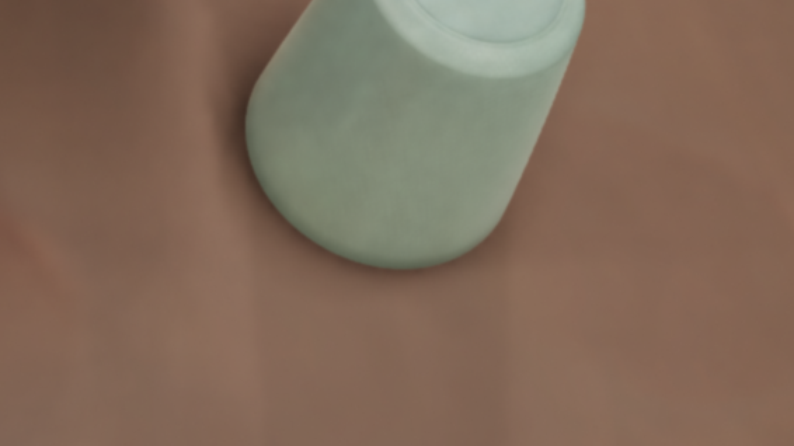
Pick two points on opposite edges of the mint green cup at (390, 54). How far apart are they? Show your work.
Physical span: about 6.7 cm
Opposite edges: (311, 2), (533, 150)
Span in the image = sqrt((533 - 311)^2 + (150 - 2)^2) = 267 px
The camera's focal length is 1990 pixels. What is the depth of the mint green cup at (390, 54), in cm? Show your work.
Depth = focal length * physical span / span in the image = 1990 * 6.7 / 267 = 49.9 cm
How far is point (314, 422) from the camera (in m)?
0.497
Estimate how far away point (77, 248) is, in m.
0.498
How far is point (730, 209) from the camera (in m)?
0.580
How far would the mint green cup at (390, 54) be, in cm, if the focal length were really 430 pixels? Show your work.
Depth = focal length * physical span / span in the image = 430 * 6.7 / 267 = 10.8 cm
